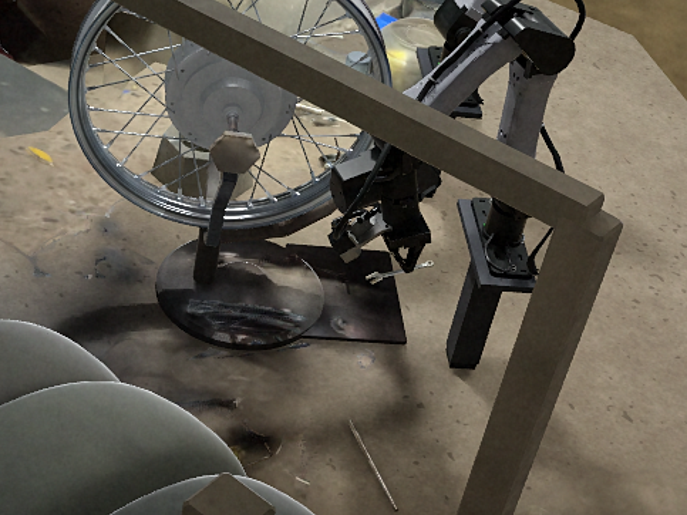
Input: What's the range from the camera to the rack near (462, 152)?
Output: That's 0.85 meters.
Input: Give me the depth of the wheel stand near (233, 298).
Output: The camera is 2.37 meters from the wheel stand near (233, 298).
Input: distance camera the surface at (525, 380)
Output: About 0.90 meters.
Input: Compute the norm of the vector from the surface at (233, 157) to the rack near (462, 152).
Output: Just about 1.21 meters.
Input: quick check: the surface at (295, 329) or the surface at (16, 68) closer to cam?
Output: The surface at (295, 329) is closer to the camera.
Input: How far back from the lens is the surface at (390, 339)?
Output: Close to 2.39 meters.
Input: how far away is the surface at (575, 234) from the camera in this shot
Output: 0.82 meters or so.
